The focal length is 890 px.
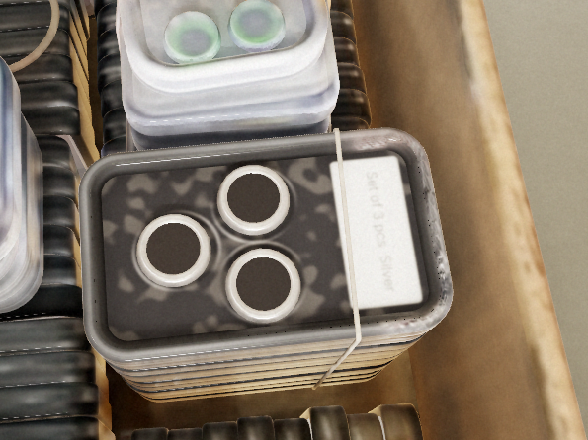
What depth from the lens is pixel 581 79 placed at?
34.2 centimetres

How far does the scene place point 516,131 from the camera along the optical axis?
334mm

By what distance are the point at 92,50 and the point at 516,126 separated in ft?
0.530

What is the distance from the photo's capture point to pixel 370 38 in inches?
12.15

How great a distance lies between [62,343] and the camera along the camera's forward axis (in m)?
0.242

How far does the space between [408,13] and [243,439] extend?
0.419 feet

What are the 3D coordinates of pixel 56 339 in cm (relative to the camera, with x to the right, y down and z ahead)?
(-6.5, 3.3, 24.2)

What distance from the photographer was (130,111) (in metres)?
0.218

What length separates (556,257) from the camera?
32.1cm

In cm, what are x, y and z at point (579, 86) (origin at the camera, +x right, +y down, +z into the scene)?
(10.9, -5.1, 34.1)

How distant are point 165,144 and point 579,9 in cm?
20.2

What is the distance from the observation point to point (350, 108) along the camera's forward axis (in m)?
0.270

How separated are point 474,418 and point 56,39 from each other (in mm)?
167

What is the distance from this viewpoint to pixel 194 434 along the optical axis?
245 mm

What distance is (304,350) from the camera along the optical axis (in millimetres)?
216

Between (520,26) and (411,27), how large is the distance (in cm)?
11.1

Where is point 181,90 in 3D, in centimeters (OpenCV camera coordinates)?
(-2.7, -3.2, 21.4)
